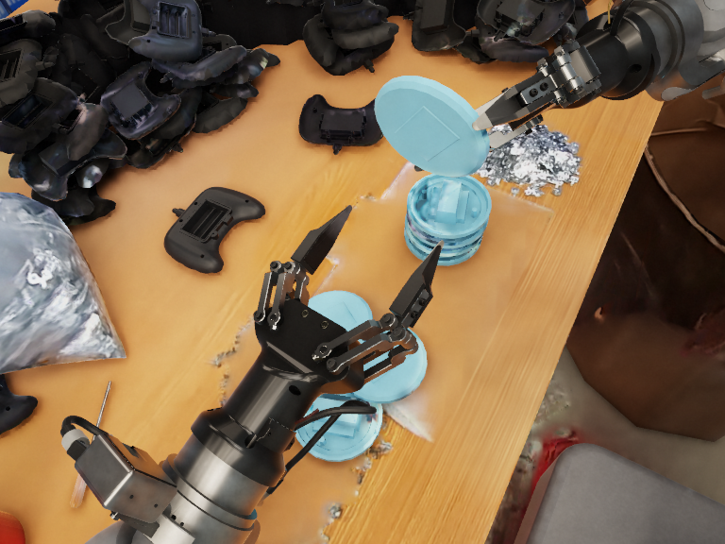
**Could you estimate how far pixel (249,66) is from the camera?
(A) 552mm (B) 785mm (C) 1115mm**
B

**How far does the camera sit from the black controller back shell at (191,236)?
(A) 285mm (B) 436mm (C) 666mm**
C

**Estimate the distance from the camera to pixel (517,98).
(A) 177mm (B) 779mm (C) 1635mm (D) 372mm**
D

**What is the depth value of pixel (510,53)?
(A) 2508mm (B) 1399mm (C) 781mm**
C

**Please tell me the depth of pixel (168,538) as seen from the camera.
(A) 1218mm (B) 622mm (C) 317mm**
C

**Q: distance between pixel (21,19) and the black controller back shell at (191,236)?
(A) 201mm (B) 285mm (C) 404mm**
C

**What's the range from the camera to pixel (1,290)?
(A) 540mm (B) 806mm (C) 1798mm (D) 1204mm**
A

